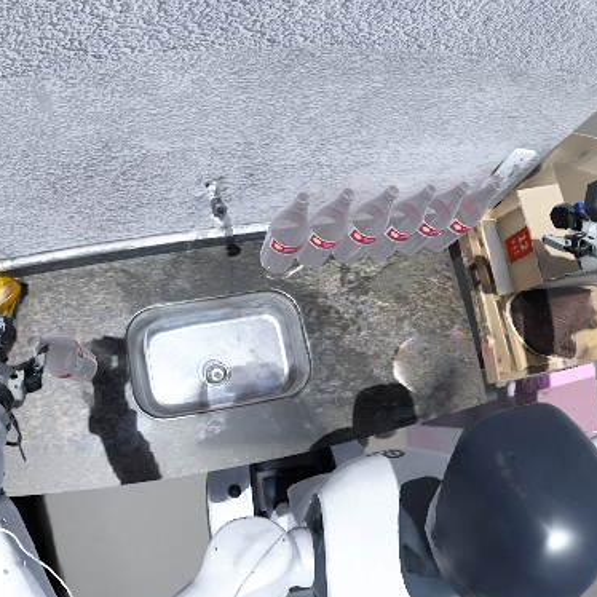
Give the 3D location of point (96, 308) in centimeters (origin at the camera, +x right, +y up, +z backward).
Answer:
(-47.1, -2.4, -99.3)

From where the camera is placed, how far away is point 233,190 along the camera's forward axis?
885mm

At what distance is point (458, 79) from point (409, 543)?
68.5cm

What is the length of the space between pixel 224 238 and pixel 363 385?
48.2cm

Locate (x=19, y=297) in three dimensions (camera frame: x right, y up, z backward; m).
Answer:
(-0.670, 0.003, -0.957)

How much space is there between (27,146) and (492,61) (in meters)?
0.736

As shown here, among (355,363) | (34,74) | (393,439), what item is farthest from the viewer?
(393,439)

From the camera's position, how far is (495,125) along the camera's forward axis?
0.808m

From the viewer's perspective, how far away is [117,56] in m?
0.475

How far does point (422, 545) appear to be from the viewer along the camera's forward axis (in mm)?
495

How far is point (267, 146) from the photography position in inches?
29.68

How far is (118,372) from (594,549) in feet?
3.107

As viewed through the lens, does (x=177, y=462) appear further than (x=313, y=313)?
No

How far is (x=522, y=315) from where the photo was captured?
3.716ft

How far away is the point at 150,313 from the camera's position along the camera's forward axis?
41.68 inches

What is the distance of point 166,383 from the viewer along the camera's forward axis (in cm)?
112.9

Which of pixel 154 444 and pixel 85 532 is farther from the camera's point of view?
pixel 85 532
